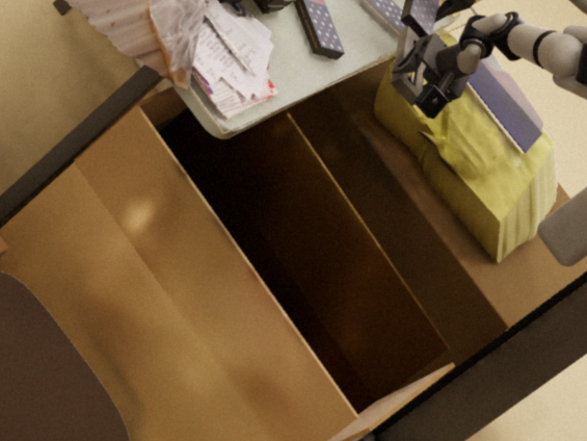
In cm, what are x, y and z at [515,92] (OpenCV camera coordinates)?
(42.9, -24.8, 518.5)

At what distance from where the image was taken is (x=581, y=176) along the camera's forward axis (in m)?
6.670

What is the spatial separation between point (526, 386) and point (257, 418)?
0.603m

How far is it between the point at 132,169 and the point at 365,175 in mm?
888

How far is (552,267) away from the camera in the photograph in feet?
17.435

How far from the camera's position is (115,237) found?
172.32 inches

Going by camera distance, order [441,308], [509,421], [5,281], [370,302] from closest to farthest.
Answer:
[5,281], [370,302], [441,308], [509,421]

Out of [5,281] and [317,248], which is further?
[317,248]

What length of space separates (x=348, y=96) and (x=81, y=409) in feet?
4.038

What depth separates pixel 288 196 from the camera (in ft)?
15.063

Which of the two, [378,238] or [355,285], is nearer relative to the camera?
[355,285]

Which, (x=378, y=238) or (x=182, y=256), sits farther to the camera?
(x=378, y=238)

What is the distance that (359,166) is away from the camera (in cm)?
511.9

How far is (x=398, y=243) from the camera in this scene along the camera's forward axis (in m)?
5.125

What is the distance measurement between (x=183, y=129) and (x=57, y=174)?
0.828 ft

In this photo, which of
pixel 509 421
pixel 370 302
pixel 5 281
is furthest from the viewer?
pixel 509 421

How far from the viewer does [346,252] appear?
14.943 ft

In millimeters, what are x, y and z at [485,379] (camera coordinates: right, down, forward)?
(339, 279, 4739)

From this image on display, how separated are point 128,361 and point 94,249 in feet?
0.638

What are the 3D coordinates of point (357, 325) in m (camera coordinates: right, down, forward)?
(0.110, 0.178, 4.574)

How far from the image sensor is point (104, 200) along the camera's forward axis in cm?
437.0

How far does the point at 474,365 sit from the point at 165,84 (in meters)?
1.140

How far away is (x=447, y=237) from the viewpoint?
509.6 centimetres
